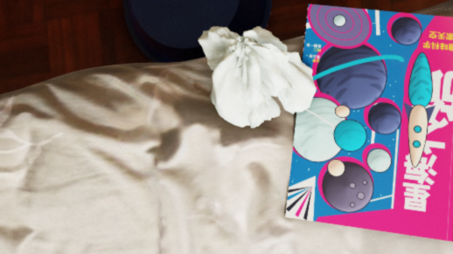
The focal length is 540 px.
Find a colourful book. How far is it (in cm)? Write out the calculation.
Position in the image: (388, 114)
Edges: (369, 229), (392, 11)
Size in pixels = sqrt((392 - 369)^2 + (229 - 11)^2) = 219 px
Physical size: about 21.1 cm
Depth = focal length * physical size / size in pixels = 540 * 21.1 / 219 = 52.0 cm
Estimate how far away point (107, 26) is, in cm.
101.5
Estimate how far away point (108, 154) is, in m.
0.538
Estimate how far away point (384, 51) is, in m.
0.525
